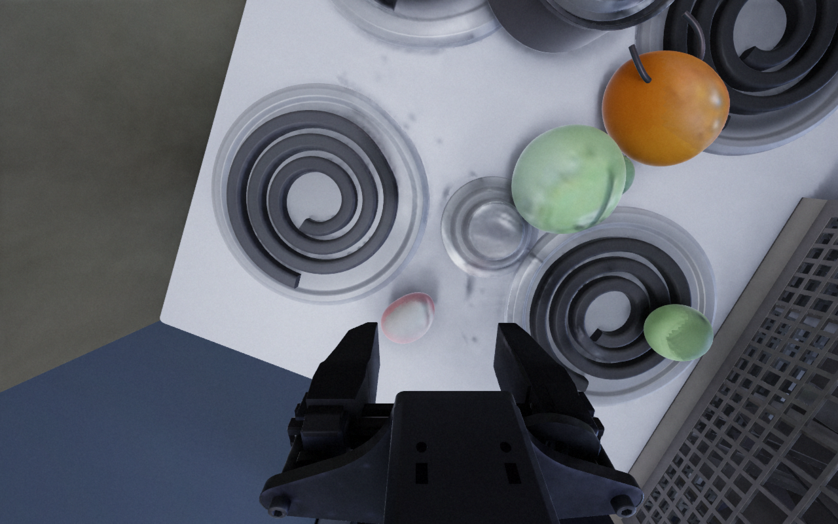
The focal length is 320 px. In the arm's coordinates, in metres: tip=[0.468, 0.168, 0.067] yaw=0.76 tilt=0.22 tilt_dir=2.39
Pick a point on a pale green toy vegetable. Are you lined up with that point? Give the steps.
Pale green toy vegetable: pixel (561, 182)
Where the gripper would land: (434, 313)
Error right in the image ≈ 0.055 m
Error up in the image ≈ 0.073 m
Image right, in the arm's axes = (cos(yaw), sin(yaw)) = (cos(0.76), sin(0.76)) = (0.725, 0.689)
Image up, in the arm's axes = (-sin(yaw), cos(yaw)) = (-0.689, 0.725)
Move = error right * image right + error up * image up = 0.055 * (0.725, 0.689) + 0.073 * (-0.689, 0.725) = (-0.010, 0.091) m
New position = tip + move = (0.468, 0.168) + (-0.010, 0.091) = (0.458, 0.259) m
Length of the move = sqrt((-0.010)^2 + 0.091^2) = 0.092 m
Lined up (within 0.02 m)? 0.092 >= 0.02, so no
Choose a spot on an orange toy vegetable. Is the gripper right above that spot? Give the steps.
Orange toy vegetable: pixel (677, 103)
Where the gripper would land: (434, 313)
Error right in the image ≈ 0.105 m
Error up in the image ≈ 0.106 m
Image right, in the arm's axes = (cos(yaw), sin(yaw)) = (cos(0.76), sin(0.76)) = (0.725, 0.689)
Image up, in the arm's axes = (-sin(yaw), cos(yaw)) = (-0.689, 0.725)
Move = error right * image right + error up * image up = 0.105 * (0.725, 0.689) + 0.106 * (-0.689, 0.725) = (0.003, 0.149) m
New position = tip + move = (0.468, 0.168) + (0.003, 0.149) = (0.471, 0.317) m
Length of the move = sqrt(0.003^2 + 0.149^2) = 0.149 m
Lined up (within 0.02 m)? 0.149 >= 0.02, so no
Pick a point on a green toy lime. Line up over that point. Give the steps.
Green toy lime: pixel (681, 327)
Where the gripper would land: (434, 313)
Error right in the image ≈ 0.125 m
Error up in the image ≈ 0.001 m
Image right, in the arm's axes = (cos(yaw), sin(yaw)) = (cos(0.76), sin(0.76)) = (0.725, 0.689)
Image up, in the arm's axes = (-sin(yaw), cos(yaw)) = (-0.689, 0.725)
Move = error right * image right + error up * image up = 0.125 * (0.725, 0.689) + 0.001 * (-0.689, 0.725) = (0.090, 0.087) m
New position = tip + move = (0.468, 0.168) + (0.090, 0.087) = (0.558, 0.255) m
Length of the move = sqrt(0.090^2 + 0.087^2) = 0.125 m
Lined up before moving (within 0.02 m)? 0.125 >= 0.02, so no
